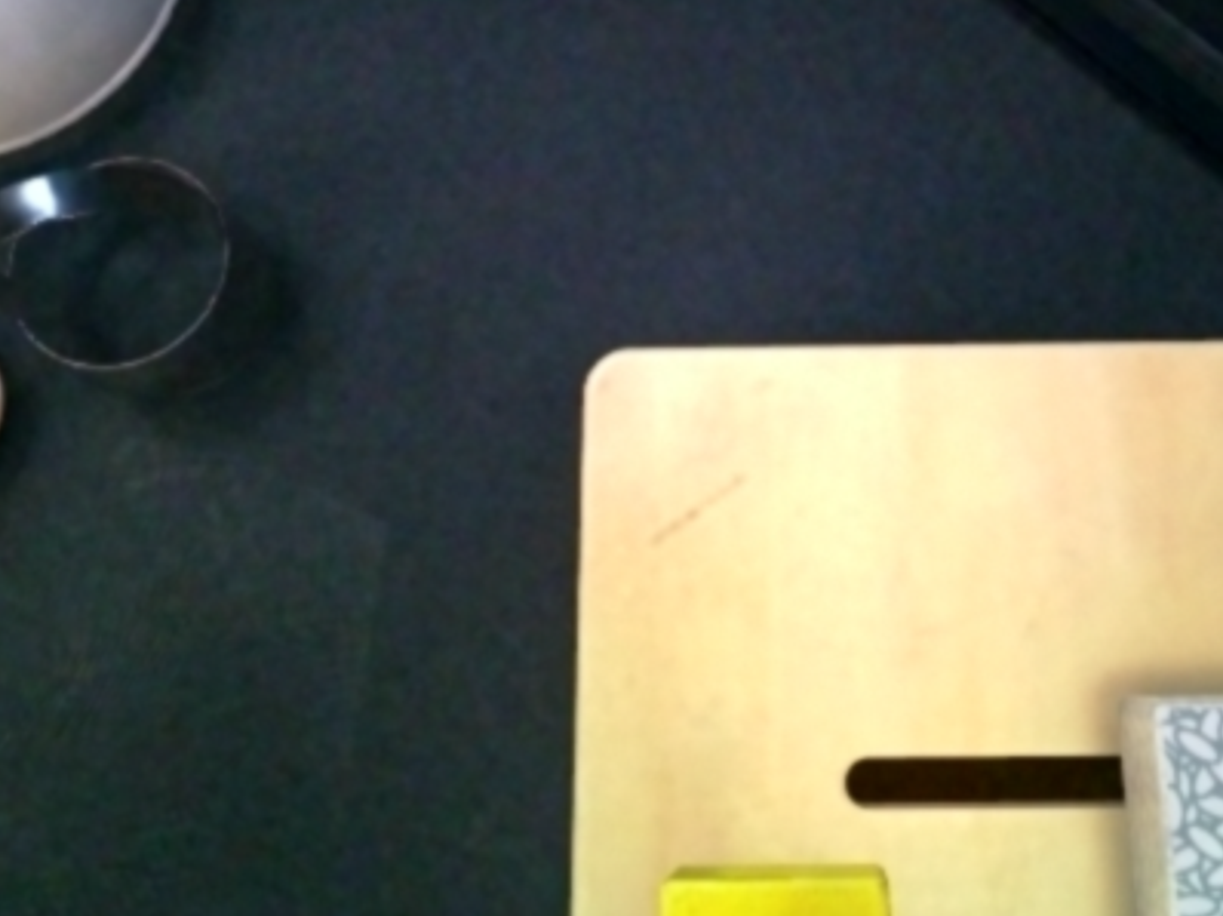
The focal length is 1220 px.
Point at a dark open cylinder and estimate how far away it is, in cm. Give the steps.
Location: (53, 262)
Edges: (51, 356), (196, 181)
Size in the image = sqrt((196 - 51)^2 + (356 - 181)^2) = 227 px
Actual size ≈ 5.8 cm
Distance from the camera = focal length * actual size / size in the image = 1220 * 5.8 / 227 = 31.2 cm
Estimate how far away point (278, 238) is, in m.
0.345
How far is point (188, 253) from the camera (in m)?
0.345
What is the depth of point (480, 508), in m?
0.325
